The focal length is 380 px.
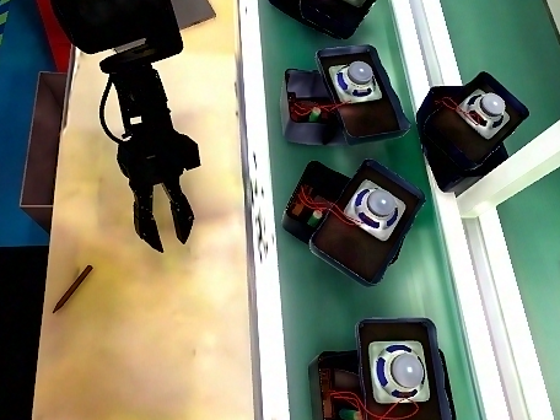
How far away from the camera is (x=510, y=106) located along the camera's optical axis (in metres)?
0.91

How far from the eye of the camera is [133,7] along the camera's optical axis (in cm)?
47.5

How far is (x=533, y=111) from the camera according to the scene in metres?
1.08

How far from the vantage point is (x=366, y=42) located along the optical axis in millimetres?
1077

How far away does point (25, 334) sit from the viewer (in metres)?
0.99

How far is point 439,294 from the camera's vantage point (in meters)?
0.80

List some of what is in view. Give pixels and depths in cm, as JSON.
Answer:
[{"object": "open cardboard box", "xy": [43, 143], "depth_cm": 132.4}]

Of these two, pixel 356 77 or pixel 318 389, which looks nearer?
pixel 318 389

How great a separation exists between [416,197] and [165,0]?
54.3 cm

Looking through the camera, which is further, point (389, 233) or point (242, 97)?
point (242, 97)

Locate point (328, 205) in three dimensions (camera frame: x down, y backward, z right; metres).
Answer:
(-0.005, -0.800, 0.102)

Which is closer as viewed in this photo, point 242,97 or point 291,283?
point 291,283

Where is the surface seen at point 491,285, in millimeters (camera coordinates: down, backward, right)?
(170, -825, 467)

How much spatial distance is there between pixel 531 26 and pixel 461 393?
3.646ft

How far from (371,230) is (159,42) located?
462 mm

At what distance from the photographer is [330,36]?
3.465 feet

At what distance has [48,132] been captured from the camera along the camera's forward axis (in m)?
1.37

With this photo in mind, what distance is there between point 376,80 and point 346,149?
0.515 feet
